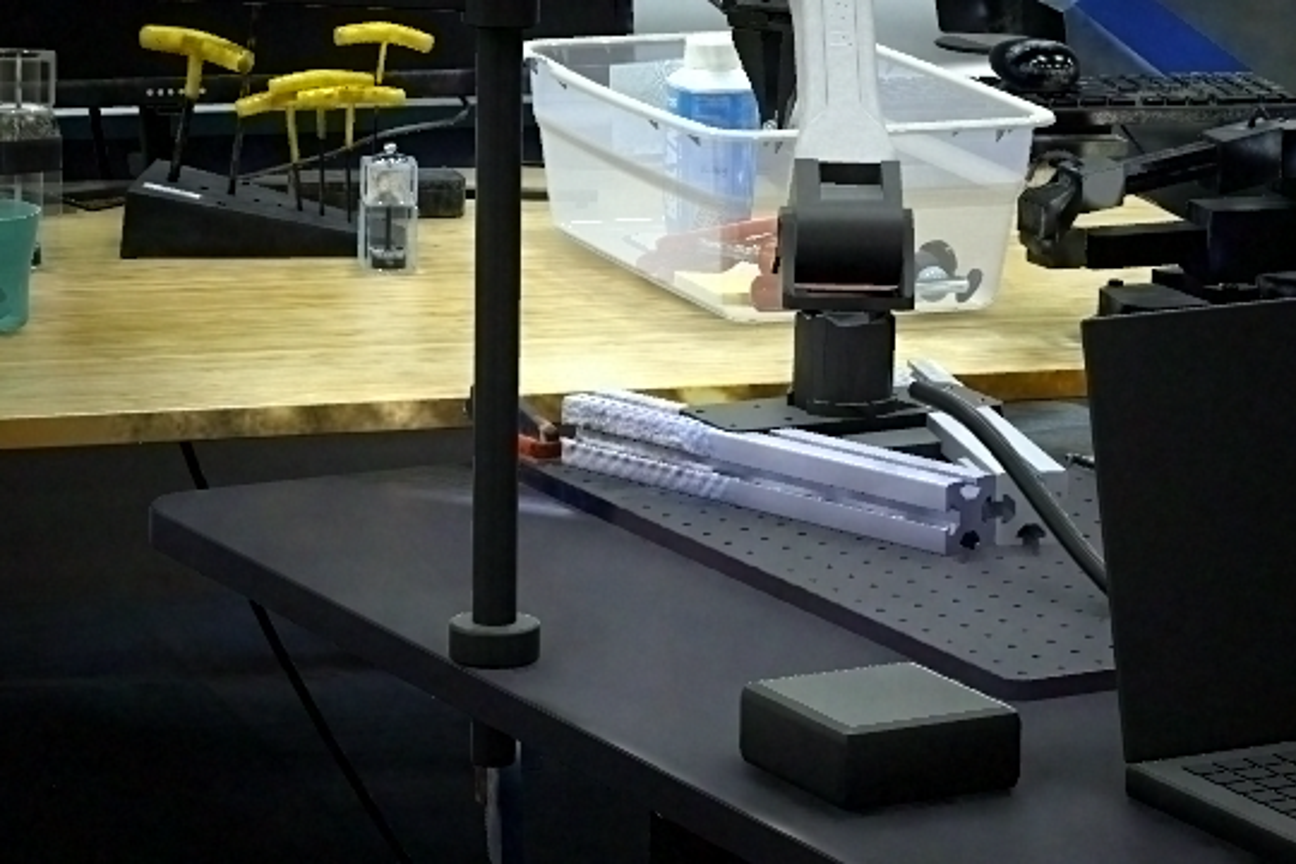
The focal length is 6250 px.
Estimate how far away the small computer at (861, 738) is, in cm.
336.0
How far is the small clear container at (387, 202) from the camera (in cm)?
440.9
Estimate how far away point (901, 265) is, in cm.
385.0
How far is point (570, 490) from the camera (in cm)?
385.5
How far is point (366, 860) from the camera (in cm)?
572.5
